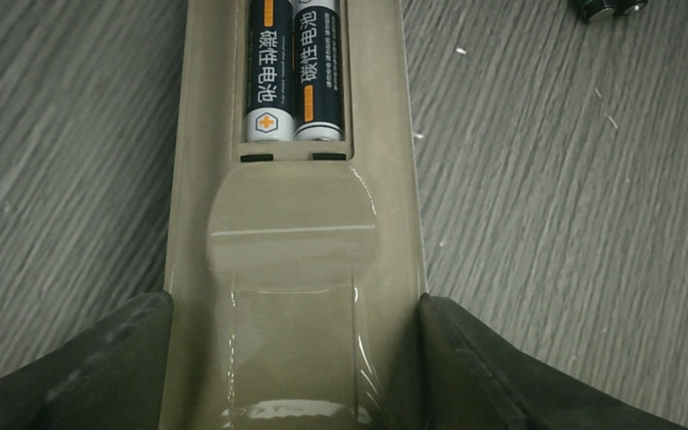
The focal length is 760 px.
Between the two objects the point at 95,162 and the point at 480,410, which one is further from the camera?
the point at 95,162

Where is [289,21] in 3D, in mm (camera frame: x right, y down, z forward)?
(-12, -43, 168)

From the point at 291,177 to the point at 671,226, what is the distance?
0.15 m

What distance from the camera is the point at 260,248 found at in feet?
0.46

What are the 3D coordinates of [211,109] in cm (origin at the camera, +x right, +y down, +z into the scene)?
(-2.8, -2.2, 15.8)

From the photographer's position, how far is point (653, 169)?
9.72 inches

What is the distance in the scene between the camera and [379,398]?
12.8 centimetres

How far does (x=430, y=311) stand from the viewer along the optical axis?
130 millimetres

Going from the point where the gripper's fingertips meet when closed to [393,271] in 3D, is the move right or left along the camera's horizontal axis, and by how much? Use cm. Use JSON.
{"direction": "right", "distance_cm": 1.9}

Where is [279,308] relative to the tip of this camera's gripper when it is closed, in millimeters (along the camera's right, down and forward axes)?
(-2, 4, -7)

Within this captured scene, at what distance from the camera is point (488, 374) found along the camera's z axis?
9.7cm

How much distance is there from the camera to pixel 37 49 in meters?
0.19

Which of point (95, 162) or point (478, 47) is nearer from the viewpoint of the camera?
point (95, 162)

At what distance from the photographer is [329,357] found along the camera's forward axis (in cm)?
12.9

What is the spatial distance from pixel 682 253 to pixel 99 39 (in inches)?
7.31

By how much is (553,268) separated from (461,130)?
4.9 cm

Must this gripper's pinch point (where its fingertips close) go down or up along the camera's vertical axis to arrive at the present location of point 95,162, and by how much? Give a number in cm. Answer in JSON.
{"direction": "up", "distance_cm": 2.6}

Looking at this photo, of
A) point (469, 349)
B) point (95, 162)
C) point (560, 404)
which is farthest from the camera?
point (95, 162)

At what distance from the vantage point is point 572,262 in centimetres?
22.6

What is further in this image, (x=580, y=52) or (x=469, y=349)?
(x=580, y=52)

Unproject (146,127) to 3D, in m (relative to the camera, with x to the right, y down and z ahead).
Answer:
(-0.051, -0.022, 0.196)

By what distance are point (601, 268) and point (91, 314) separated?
5.75 inches

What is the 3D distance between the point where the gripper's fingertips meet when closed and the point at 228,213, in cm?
1.9

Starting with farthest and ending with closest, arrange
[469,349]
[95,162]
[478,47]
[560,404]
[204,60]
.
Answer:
[478,47]
[95,162]
[204,60]
[469,349]
[560,404]

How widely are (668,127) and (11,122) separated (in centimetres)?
20.3

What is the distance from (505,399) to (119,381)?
2.11 inches

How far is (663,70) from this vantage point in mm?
262
